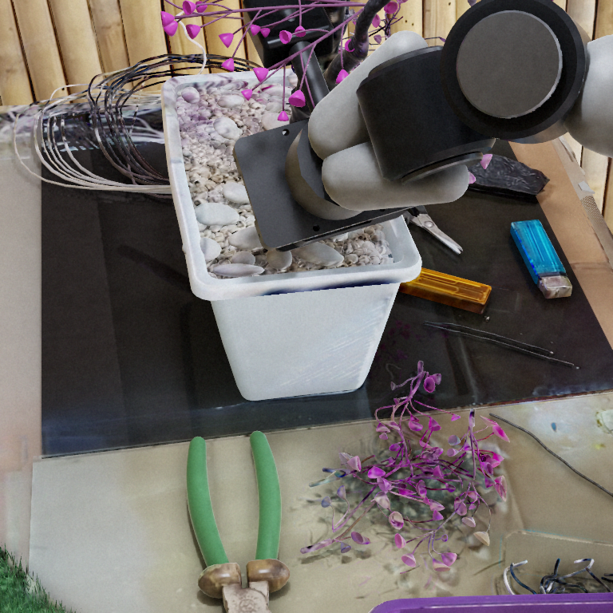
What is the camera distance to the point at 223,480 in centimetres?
78.6

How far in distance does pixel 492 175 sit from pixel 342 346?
284 mm

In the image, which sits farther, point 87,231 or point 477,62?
point 87,231

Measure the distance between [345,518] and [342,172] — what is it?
0.253 metres

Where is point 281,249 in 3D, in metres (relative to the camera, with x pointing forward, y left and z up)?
(0.703, 0.015, 0.033)

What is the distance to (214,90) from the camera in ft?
3.012

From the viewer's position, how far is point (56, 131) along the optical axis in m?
1.079

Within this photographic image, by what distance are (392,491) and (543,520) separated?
0.322 ft

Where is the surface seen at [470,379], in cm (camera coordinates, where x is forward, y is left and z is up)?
(85.4, -11.7, -5.2)

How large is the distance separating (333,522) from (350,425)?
98mm

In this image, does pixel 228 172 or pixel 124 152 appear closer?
pixel 228 172

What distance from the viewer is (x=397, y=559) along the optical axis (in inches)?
29.19

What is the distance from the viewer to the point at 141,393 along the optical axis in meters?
0.840

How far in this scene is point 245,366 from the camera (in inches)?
31.66

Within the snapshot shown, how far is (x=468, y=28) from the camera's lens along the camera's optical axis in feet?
1.731

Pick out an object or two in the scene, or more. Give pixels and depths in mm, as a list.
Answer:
- blue lighter (548,266): 928 mm
- wire coil (157,187): 1004 mm
- green handled pliers (269,571): 709 mm
- artificial purple flower tree (353,57): 700 mm

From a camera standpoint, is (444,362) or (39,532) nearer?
(39,532)

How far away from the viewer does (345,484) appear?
784mm
